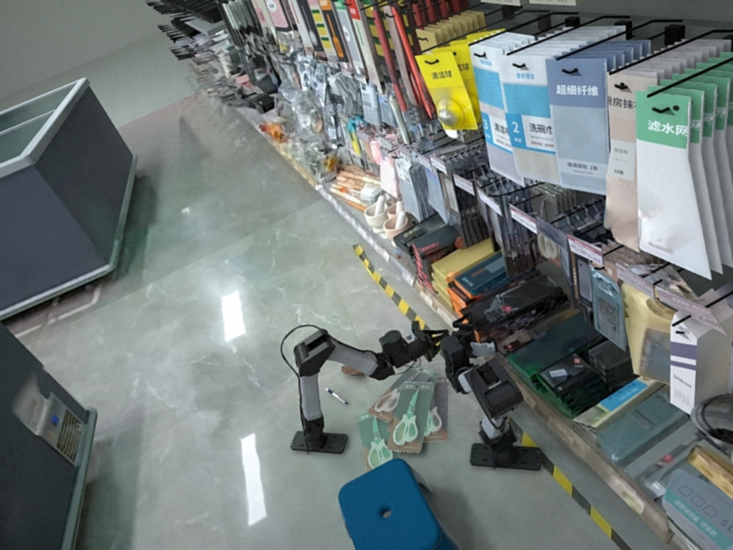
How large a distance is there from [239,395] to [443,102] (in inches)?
54.23

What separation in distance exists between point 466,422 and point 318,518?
0.539 m

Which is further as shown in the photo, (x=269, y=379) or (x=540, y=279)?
(x=269, y=379)

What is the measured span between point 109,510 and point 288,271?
1.300 meters

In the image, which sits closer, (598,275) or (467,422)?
(598,275)

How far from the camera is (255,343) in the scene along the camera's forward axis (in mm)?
2322

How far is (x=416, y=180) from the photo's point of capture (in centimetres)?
201.1

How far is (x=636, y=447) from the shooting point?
1291mm

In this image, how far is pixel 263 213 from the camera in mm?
3320

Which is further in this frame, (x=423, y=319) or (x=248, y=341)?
(x=248, y=341)

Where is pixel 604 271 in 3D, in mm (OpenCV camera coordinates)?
(531, -9, 1170)

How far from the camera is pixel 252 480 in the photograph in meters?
1.756

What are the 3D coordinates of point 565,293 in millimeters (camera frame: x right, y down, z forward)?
(654, 62, 1722)

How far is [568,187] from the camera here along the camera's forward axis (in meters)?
1.176

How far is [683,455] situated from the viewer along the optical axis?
1.253 m

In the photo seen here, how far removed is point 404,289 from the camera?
2.293m

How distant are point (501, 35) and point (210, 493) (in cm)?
164.1
